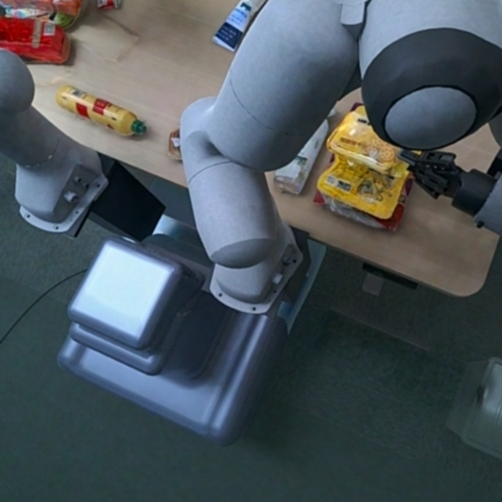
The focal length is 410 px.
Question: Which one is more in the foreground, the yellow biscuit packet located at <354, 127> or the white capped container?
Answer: yellow biscuit packet

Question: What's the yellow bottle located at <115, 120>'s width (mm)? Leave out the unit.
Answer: 58

